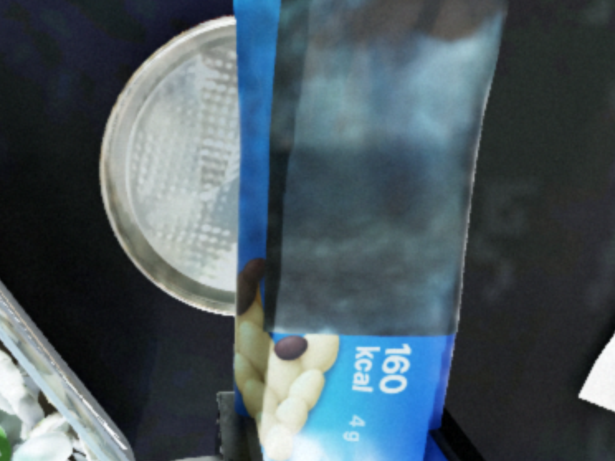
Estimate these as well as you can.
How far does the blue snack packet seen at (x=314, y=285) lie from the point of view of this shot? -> About 14.3 centimeters.
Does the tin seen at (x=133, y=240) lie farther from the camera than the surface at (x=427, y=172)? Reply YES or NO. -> YES
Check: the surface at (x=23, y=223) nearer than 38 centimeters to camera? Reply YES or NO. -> YES
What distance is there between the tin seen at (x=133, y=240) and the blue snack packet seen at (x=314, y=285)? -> They're about 9.3 centimeters apart.
